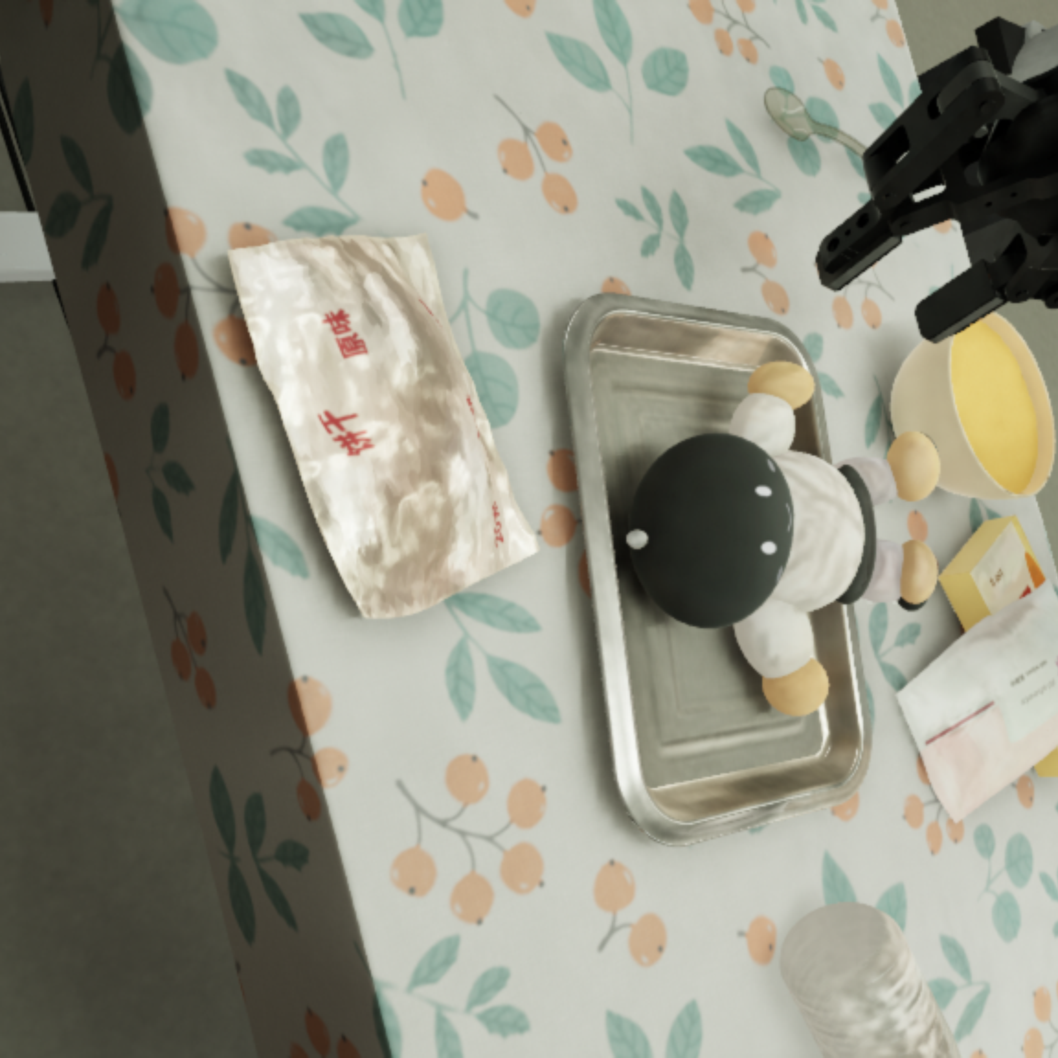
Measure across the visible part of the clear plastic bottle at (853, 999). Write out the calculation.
Physical size ≈ 5.8 cm
Opposite edges: (806, 1023), (920, 967)
Size in pixels = √((920 − 806)² + (1023 − 967)²) = 127 px
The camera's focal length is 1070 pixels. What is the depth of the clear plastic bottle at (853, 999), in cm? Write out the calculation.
Depth = focal length × physical size ÷ size in pixels = 1070 × 5.8 ÷ 127 = 48.9 cm
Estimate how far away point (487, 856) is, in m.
0.430
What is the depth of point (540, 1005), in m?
0.432
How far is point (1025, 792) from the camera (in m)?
0.677
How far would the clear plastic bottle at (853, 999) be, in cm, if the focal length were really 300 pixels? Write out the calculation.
Depth = focal length × physical size ÷ size in pixels = 300 × 5.8 ÷ 127 = 13.7 cm
